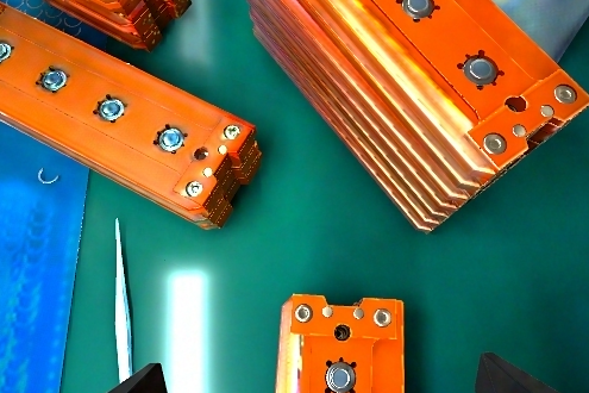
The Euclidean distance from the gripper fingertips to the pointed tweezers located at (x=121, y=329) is 0.163 m.
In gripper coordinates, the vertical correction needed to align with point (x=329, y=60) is 0.080 m up.
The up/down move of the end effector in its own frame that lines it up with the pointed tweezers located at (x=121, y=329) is 0.063 m down.
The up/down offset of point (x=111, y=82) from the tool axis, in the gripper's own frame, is 0.068 m up.
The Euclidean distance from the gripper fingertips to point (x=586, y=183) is 0.241 m.
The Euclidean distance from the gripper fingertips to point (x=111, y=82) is 0.205 m.
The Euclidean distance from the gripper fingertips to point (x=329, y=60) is 0.153 m.
